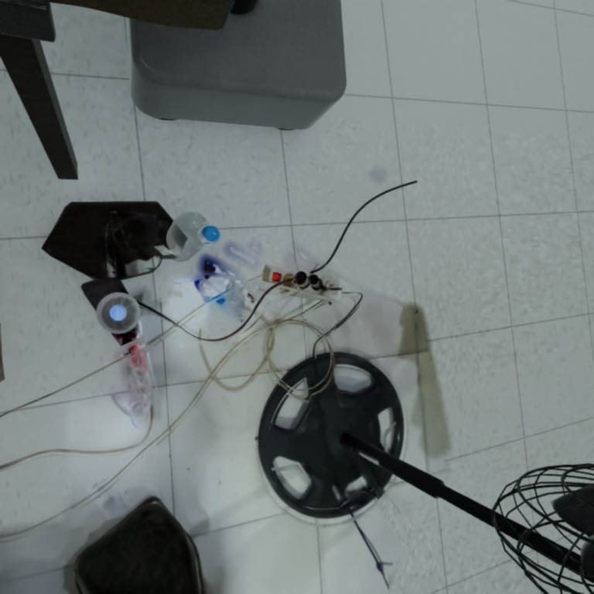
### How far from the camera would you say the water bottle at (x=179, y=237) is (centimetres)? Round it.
96 cm.

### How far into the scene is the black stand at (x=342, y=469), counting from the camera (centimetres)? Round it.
133 cm.

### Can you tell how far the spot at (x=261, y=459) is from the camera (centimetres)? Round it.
126 cm.

